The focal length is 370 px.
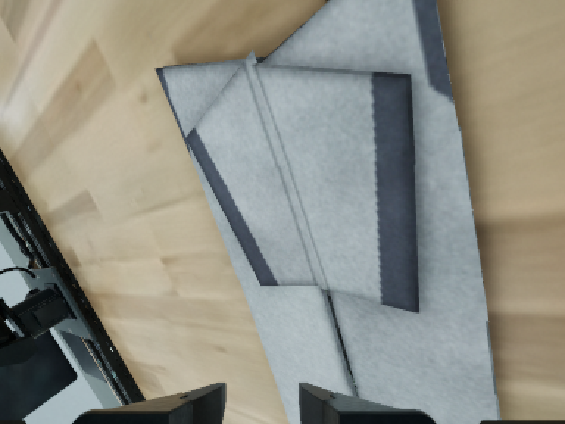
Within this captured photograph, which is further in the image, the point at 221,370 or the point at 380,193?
the point at 221,370

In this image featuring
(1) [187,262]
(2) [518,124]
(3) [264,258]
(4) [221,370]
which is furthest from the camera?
(4) [221,370]

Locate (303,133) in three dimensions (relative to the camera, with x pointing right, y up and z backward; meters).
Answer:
(0.010, 0.036, -0.168)

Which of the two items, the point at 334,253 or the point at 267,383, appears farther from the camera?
the point at 267,383

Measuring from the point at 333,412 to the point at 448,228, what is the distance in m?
0.084

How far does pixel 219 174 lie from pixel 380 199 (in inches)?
3.95

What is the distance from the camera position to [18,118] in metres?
0.425

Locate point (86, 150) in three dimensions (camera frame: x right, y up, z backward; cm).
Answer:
(-18.8, 5.8, -34.9)

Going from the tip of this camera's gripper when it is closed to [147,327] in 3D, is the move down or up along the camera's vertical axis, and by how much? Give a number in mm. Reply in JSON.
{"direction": "down", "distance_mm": 59}

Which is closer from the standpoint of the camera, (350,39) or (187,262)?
(350,39)

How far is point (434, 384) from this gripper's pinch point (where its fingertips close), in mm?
88

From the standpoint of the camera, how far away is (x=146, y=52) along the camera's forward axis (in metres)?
0.233

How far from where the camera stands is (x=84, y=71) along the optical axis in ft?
0.950

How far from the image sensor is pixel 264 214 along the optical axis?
8.19 inches

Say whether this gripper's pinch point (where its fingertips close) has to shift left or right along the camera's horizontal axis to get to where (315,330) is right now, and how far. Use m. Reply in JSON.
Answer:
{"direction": "right", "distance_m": 0.030}

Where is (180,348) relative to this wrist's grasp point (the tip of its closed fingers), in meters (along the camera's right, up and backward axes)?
(-0.106, -0.070, -0.239)

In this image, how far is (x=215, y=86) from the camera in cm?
19.5

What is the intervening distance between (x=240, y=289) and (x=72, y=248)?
34.2 centimetres

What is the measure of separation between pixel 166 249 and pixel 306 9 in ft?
0.790

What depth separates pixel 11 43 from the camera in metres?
0.352

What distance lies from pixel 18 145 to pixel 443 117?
0.519m

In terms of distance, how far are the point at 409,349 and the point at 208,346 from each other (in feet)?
0.763

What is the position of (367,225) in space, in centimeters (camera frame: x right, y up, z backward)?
(3.8, -0.6, -16.8)

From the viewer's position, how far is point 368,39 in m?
0.137

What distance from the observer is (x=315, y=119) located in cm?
16.1

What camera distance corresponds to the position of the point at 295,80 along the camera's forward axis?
0.522 feet

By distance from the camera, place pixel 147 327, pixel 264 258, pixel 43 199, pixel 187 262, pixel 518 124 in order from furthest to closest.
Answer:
pixel 43 199
pixel 147 327
pixel 187 262
pixel 264 258
pixel 518 124
